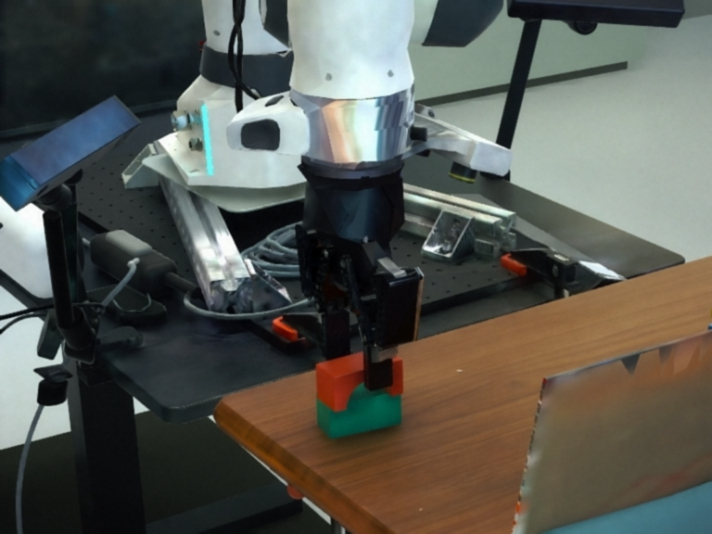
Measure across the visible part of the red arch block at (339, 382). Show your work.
True size ~ 4.2 cm
Endpoints: (339, 357), (341, 410)
Apparent size = sqrt((341 - 339)**2 + (410 - 357)**2) = 53 px
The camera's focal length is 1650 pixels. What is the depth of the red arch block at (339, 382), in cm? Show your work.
Distance = focal length * true size / apparent size = 1650 * 4.2 / 53 = 130.8 cm
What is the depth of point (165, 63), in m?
2.224
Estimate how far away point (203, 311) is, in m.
1.550
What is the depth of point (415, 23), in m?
1.210
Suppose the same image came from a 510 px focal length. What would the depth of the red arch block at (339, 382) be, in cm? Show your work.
Distance = focal length * true size / apparent size = 510 * 4.2 / 53 = 40.4 cm
